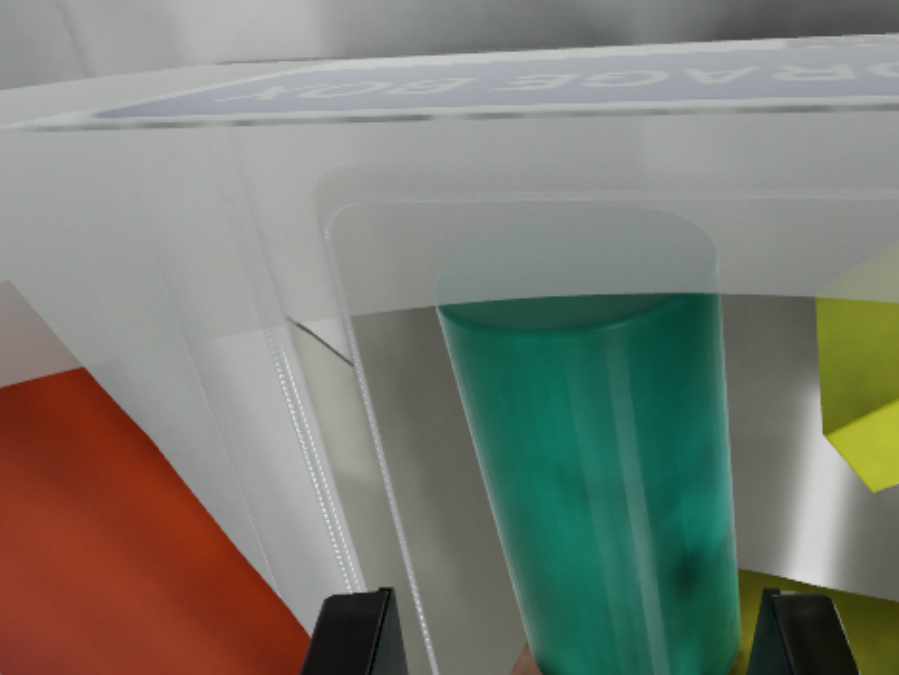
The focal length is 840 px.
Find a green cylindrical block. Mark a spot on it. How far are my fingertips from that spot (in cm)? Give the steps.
Where the fingertips would meet: at (576, 646), depth ≈ 8.9 cm
Green cylindrical block: at (561, 438), depth ≈ 8.3 cm
Forward = object depth - fingertip depth = 8.3 - 8.9 = -0.6 cm
Right of the fingertips ≈ -0.2 cm
Down from the fingertips ≈ -2.2 cm
Distance = √(forward² + right² + down²) = √((-0.6)² + (-0.2)² + (-2.2)²) = 2.3 cm
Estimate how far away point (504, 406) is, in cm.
8.3
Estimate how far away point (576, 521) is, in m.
0.089
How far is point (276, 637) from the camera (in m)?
0.115
